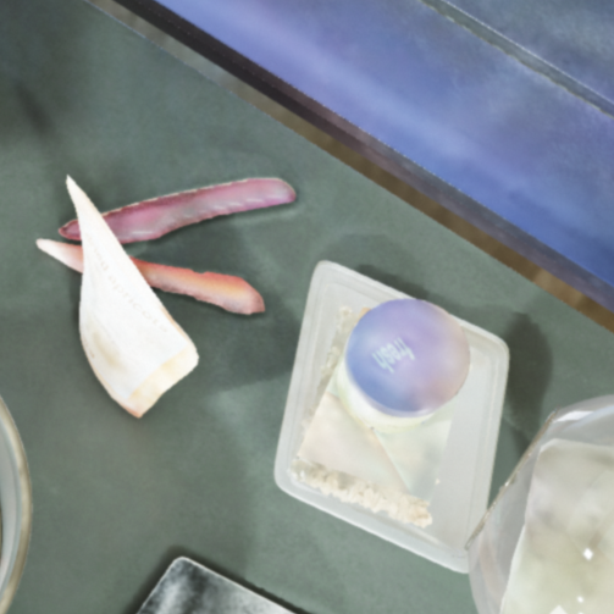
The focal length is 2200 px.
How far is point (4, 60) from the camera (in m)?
1.74
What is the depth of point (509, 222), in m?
2.08
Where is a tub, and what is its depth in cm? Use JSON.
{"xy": [385, 369], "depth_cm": 152.5}
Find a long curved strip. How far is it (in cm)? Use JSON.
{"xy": [209, 202], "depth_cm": 169.9}
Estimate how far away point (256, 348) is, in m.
1.66
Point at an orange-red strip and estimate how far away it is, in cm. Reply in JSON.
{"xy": [188, 281], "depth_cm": 167.0}
